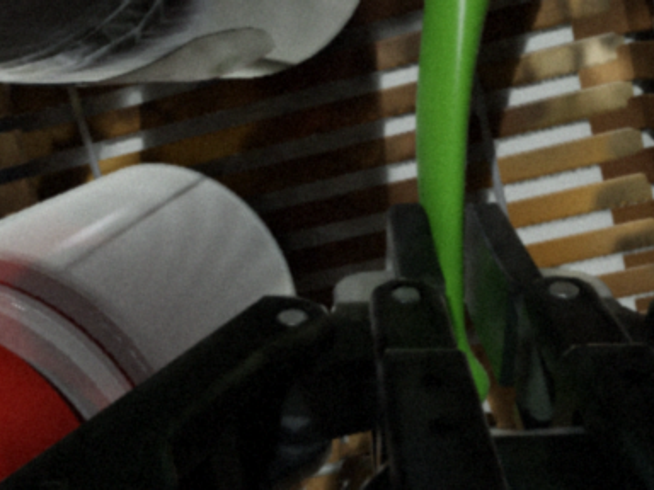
Tell me which of the spot at <65, 172> and the spot at <491, 300> is more distant from the lens. spot at <65, 172>
Which has the larger distance to the camera, the spot at <395, 85> or the spot at <2, 398>? spot at <395, 85>
Report the depth value at the spot at <639, 324>. Answer in m. 0.13
Determine whether the spot at <450, 55> is located at a distance greater than 0.4 meters from the camera. (yes/no) no
How far does the spot at <539, 252> lie from the point of view of this shot in m? 0.21
